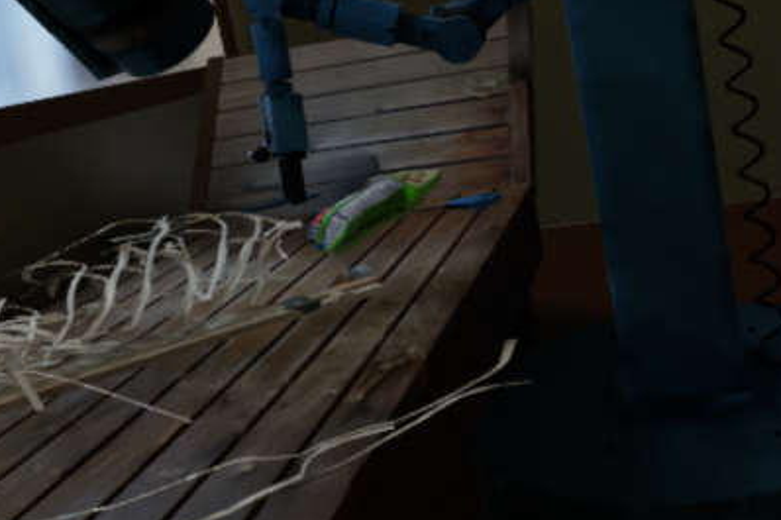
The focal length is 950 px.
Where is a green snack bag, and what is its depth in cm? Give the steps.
Location: (356, 218)
Endpoints: (312, 245), (438, 169)
Size in pixels = √((438 − 312)² + (245 − 169)²) = 147 px
Actual size ≈ 19.5 cm
Depth = focal length × actual size ÷ size in pixels = 950 × 19.5 ÷ 147 = 126.0 cm
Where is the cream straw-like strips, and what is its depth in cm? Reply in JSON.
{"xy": [26, 389], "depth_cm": 61.7}
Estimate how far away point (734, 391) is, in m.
1.11
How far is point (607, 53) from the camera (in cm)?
105.5
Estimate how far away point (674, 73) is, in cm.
104.9
